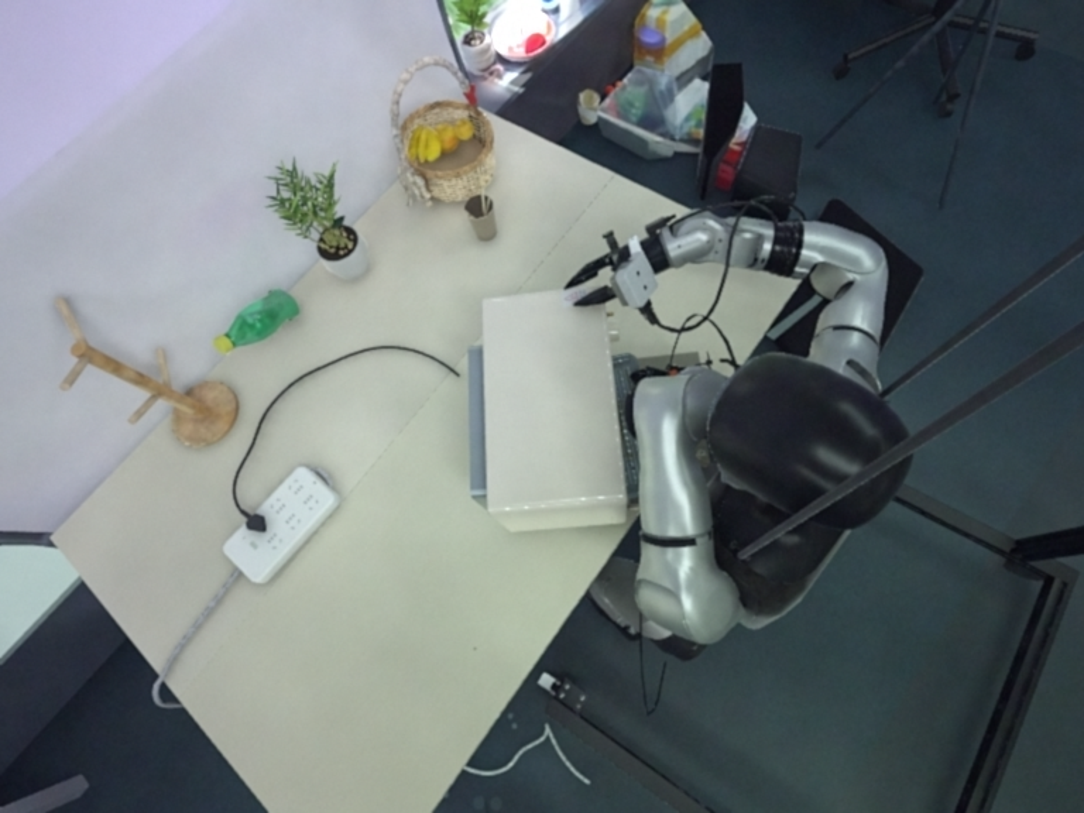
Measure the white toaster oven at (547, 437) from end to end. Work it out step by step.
True span ≈ 32.4 cm
Edge pixels: (530, 293), (558, 527)
Span in pixels = sqrt((558 - 530)^2 + (527 - 293)^2) = 236 px
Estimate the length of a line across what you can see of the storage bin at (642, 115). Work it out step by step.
True span ≈ 32.0 cm
Edge pixels: (581, 120), (675, 109)
Span in pixels = sqrt((675 - 581)^2 + (120 - 109)^2) = 95 px
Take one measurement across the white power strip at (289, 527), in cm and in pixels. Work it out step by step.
True span ≈ 9.1 cm
Edge pixels: (264, 503), (304, 541)
Span in pixels = sqrt((304 - 264)^2 + (541 - 503)^2) = 55 px
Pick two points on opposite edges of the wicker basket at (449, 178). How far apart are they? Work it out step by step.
True span ≈ 24.7 cm
Edge pixels: (430, 55), (453, 201)
Span in pixels = sqrt((453 - 430)^2 + (201 - 55)^2) = 148 px
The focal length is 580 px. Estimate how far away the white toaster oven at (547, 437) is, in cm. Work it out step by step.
Distance = focal length * true span / span in pixels = 580 * 32.4 / 236 = 79.6 cm
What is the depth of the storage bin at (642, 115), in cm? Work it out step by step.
Distance = focal length * true span / span in pixels = 580 * 32.0 / 95 = 195.4 cm
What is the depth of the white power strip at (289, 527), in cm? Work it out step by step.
Distance = focal length * true span / span in pixels = 580 * 9.1 / 55 = 96.0 cm
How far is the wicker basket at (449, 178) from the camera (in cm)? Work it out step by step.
Distance = focal length * true span / span in pixels = 580 * 24.7 / 148 = 96.8 cm
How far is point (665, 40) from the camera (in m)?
1.954
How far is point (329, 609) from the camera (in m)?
0.888
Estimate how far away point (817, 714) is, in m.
1.421
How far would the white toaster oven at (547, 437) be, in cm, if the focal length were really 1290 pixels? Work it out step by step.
Distance = focal length * true span / span in pixels = 1290 * 32.4 / 236 = 177.1 cm
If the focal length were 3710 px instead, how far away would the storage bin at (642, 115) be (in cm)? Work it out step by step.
Distance = focal length * true span / span in pixels = 3710 * 32.0 / 95 = 1249.7 cm
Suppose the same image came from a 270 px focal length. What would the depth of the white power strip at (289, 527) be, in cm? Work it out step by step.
Distance = focal length * true span / span in pixels = 270 * 9.1 / 55 = 44.7 cm
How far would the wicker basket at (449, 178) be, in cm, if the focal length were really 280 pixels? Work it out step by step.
Distance = focal length * true span / span in pixels = 280 * 24.7 / 148 = 46.7 cm
